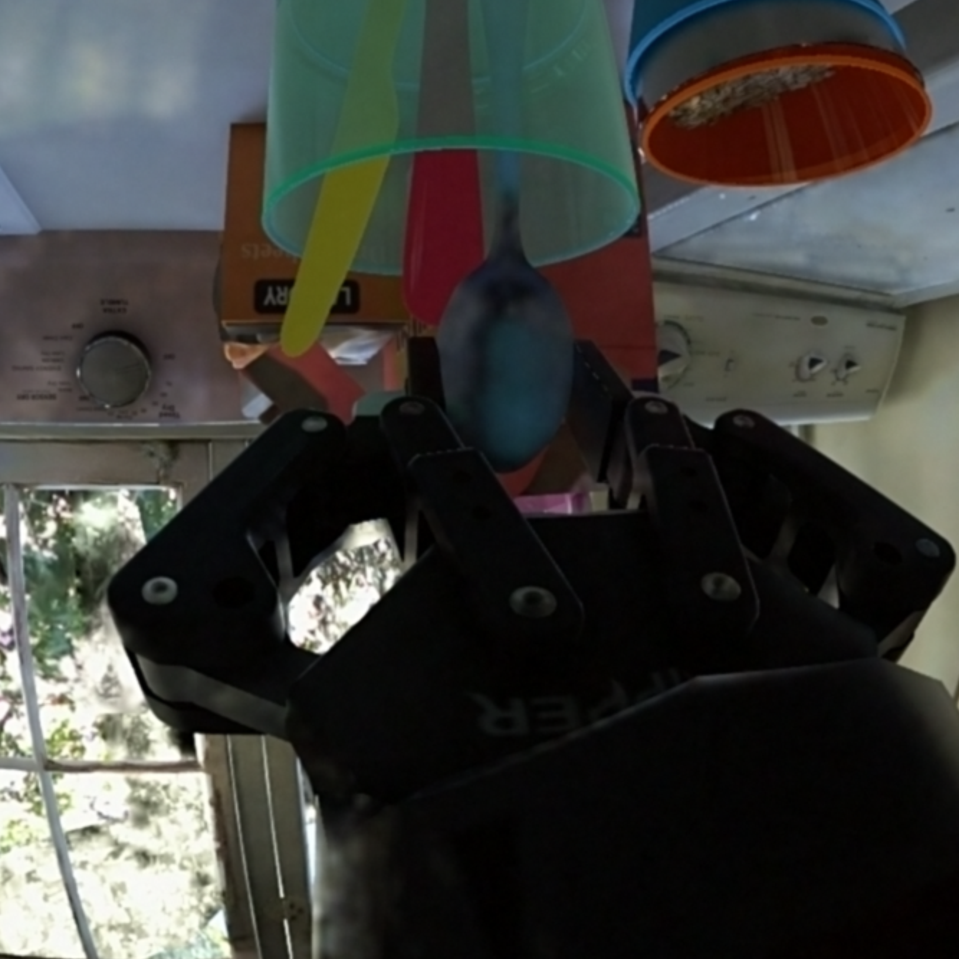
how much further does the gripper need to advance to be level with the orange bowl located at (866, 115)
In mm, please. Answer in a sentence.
Along the tool axis, the orange bowl located at (866, 115) sits beyond the tool tip by 88 millimeters.
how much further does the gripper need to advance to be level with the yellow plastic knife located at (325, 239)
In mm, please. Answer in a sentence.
Along the tool axis, the yellow plastic knife located at (325, 239) sits beyond the tool tip by 9 millimeters.
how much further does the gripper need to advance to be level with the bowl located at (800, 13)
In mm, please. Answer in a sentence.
Along the tool axis, the bowl located at (800, 13) sits beyond the tool tip by 35 millimeters.
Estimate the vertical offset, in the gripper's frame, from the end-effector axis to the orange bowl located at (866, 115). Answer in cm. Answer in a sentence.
In the gripper's own frame, the vertical correction needed to align with the orange bowl located at (866, 115) is 8.1 centimeters up.
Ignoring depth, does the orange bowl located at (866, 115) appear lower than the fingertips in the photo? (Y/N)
N.
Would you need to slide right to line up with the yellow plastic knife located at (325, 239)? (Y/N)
N
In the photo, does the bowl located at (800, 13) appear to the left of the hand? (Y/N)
N
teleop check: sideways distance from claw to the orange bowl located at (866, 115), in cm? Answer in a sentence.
Measured sideways from the fingers, the position of the orange bowl located at (866, 115) is 17.9 centimeters to the right.
